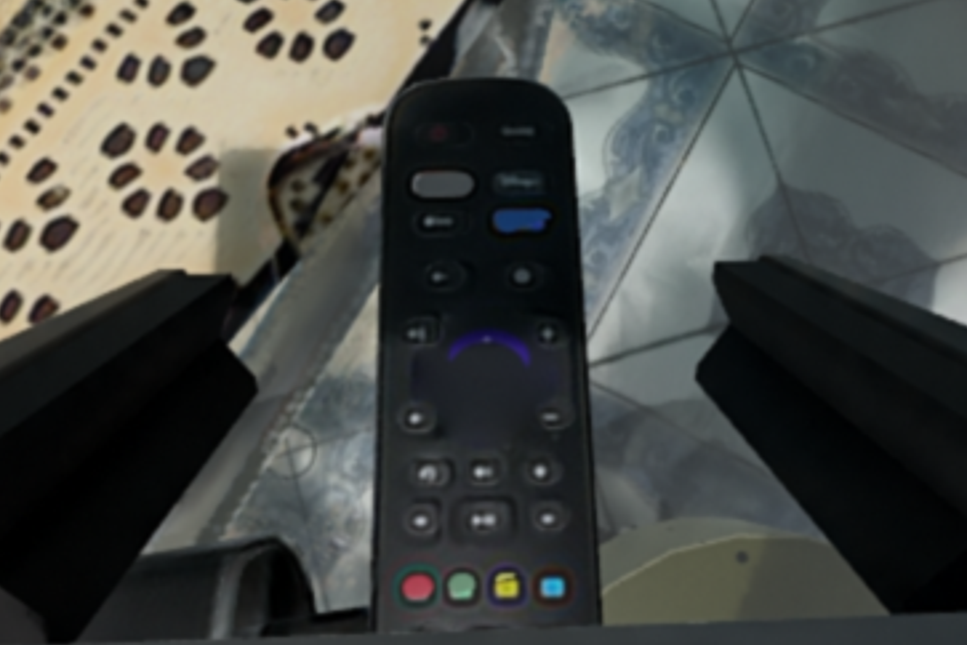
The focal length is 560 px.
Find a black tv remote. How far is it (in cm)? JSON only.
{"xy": [504, 358], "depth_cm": 12.8}
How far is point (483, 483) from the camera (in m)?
0.124
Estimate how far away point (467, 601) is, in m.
0.120
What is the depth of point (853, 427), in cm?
6.5
